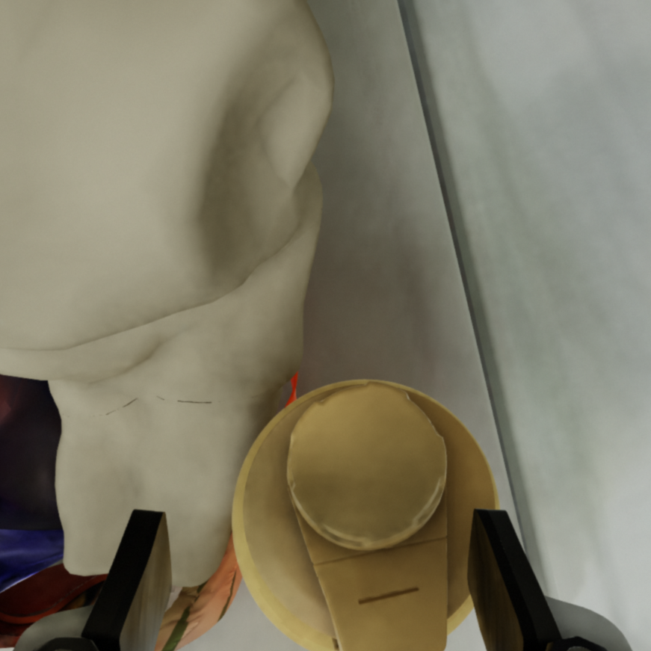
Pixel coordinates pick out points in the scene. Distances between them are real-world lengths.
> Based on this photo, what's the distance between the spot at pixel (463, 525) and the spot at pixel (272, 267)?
distance from the spot at pixel (463, 525) to the spot at pixel (272, 267) is roughly 9.7 cm
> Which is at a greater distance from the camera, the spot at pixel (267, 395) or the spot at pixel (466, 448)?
Of the two, the spot at pixel (267, 395) and the spot at pixel (466, 448), the farther is the spot at pixel (267, 395).
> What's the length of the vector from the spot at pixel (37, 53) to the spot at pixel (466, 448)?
The real-world distance between the spot at pixel (37, 53) and the spot at pixel (466, 448) is approximately 13.8 cm.
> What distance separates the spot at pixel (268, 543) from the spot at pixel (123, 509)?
Straight-line distance, the spot at pixel (268, 543) to the spot at pixel (123, 509): 11.0 cm.
